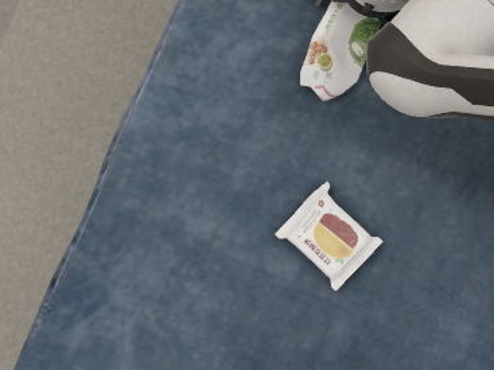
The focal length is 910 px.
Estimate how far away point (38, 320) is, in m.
1.084
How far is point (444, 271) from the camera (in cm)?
108.9
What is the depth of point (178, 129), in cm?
111.8
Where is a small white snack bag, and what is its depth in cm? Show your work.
Location: (327, 221)
Endpoints: (300, 207), (362, 264)
Size in pixels = sqrt((362 - 300)^2 + (264 - 207)^2) = 84 px
Actual size: about 9.9 cm
Distance = focal length * actual size / size in pixels = 910 * 9.9 / 84 = 107.2 cm
